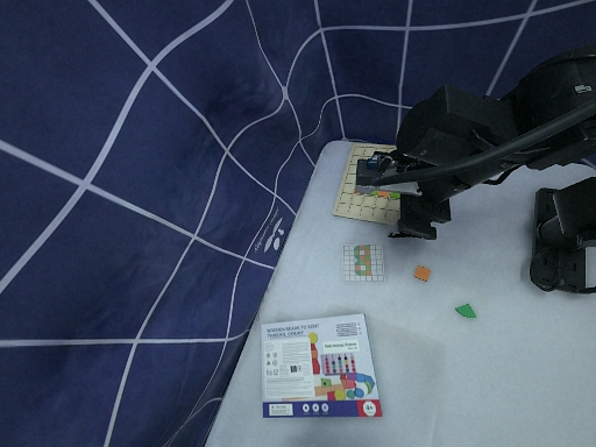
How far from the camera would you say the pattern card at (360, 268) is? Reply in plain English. That's 21.4 inches.
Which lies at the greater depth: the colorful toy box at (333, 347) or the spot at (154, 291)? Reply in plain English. It's the colorful toy box at (333, 347).
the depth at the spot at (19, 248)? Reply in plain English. It's roughly 7.7 inches from the lens.
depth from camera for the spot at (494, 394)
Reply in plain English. It's about 15.9 inches away.
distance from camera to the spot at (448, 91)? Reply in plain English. Close to 8.9 inches.
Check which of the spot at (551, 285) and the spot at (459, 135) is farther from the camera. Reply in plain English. The spot at (551, 285).
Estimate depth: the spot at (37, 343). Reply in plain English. 9.0 inches.
